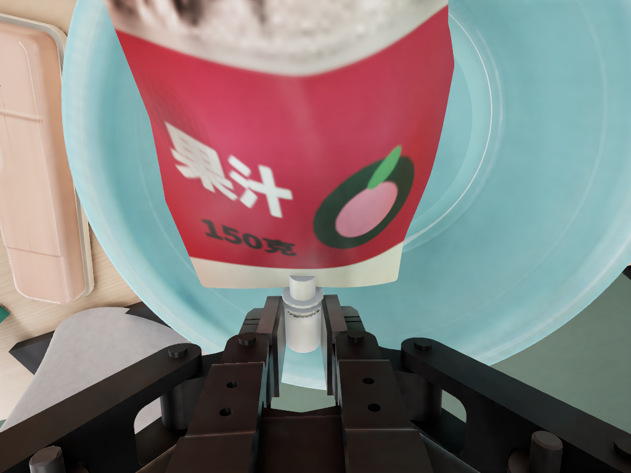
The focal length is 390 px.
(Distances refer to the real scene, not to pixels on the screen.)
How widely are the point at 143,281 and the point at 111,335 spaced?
0.443ft

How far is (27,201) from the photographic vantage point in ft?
0.79

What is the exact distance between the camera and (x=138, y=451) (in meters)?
0.10

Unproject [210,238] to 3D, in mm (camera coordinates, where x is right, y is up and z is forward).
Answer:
(-36, -1, 134)

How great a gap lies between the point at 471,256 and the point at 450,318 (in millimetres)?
41

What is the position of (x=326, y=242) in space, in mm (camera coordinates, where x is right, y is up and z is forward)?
(4, -2, 124)

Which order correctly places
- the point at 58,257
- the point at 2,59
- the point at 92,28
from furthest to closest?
the point at 58,257 > the point at 2,59 > the point at 92,28

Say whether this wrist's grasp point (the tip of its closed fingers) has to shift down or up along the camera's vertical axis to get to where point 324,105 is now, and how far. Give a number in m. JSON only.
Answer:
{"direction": "up", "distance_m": 0.067}

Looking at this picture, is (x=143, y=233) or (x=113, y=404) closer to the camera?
(x=113, y=404)

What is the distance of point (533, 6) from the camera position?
0.524ft

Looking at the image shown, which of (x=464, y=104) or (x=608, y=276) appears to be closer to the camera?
(x=608, y=276)

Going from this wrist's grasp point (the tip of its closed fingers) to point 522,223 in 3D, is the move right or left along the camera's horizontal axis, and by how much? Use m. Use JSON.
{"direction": "right", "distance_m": 0.118}

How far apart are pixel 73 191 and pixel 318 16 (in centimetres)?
23.1

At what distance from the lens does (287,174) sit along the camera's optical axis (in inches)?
4.14

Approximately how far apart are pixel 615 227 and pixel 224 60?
172mm

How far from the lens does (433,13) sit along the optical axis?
97mm

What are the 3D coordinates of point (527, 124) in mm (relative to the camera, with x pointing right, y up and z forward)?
(113, 60, 206)

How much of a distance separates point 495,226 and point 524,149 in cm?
4.6

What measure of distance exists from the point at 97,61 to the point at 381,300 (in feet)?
0.63

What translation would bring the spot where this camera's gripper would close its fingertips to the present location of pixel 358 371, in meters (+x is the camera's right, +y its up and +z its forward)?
(0.014, 0.005, -0.065)

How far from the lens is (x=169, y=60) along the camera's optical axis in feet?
0.32

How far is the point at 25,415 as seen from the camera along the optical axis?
9.64 inches

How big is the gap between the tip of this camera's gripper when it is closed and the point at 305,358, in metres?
0.08

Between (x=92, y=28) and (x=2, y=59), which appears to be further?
(x=2, y=59)

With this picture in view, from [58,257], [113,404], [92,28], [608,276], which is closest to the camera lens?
[113,404]

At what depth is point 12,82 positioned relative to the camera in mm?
205

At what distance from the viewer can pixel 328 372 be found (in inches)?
4.82
